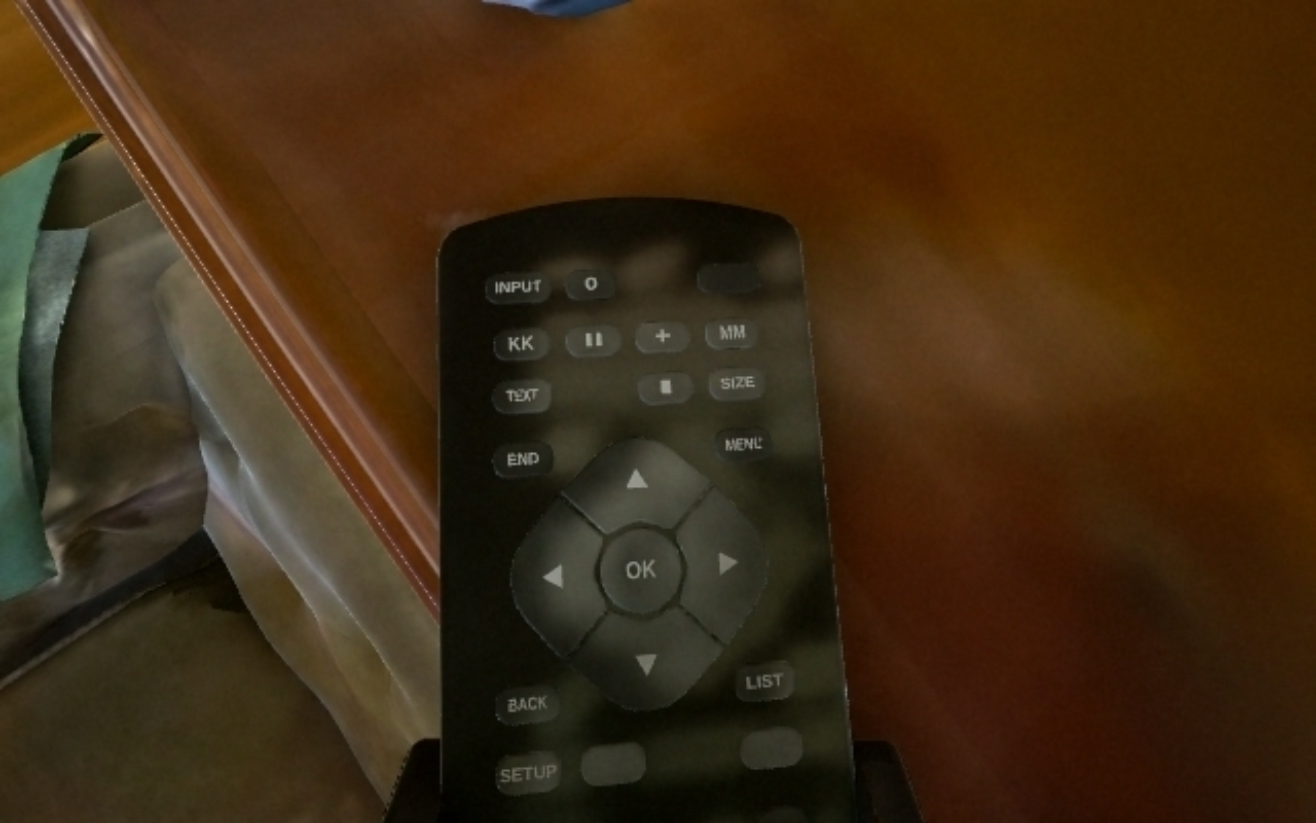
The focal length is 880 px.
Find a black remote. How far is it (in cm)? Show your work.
Pixel: (597, 447)
Endpoints: (438, 512), (828, 509)
Apparent size = sqrt((828 - 438)^2 + (512 - 509)^2) = 390 px
True size ≈ 5.3 cm
Depth = focal length * true size / apparent size = 880 * 5.3 / 390 = 12.0 cm
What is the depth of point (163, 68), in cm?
15.7
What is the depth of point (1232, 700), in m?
0.153
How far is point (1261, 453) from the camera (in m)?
0.162
